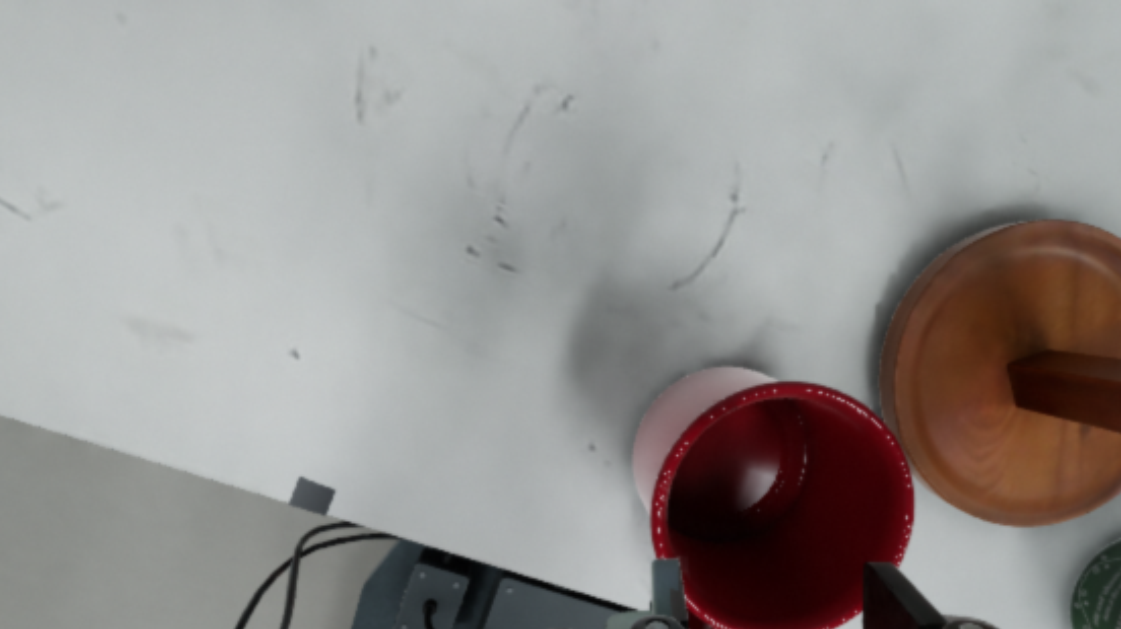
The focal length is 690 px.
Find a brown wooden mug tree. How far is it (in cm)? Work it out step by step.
Location: (1008, 421)
Edges: (1003, 225), (1098, 508)
Size in the image = sqrt((1098 - 1003)^2 + (508 - 225)^2) = 299 px
True size: about 14.9 cm
Depth = focal length * true size / size in the image = 690 * 14.9 / 299 = 34.4 cm
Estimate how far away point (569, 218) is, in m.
0.323
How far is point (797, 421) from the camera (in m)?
0.341
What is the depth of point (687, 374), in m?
0.337
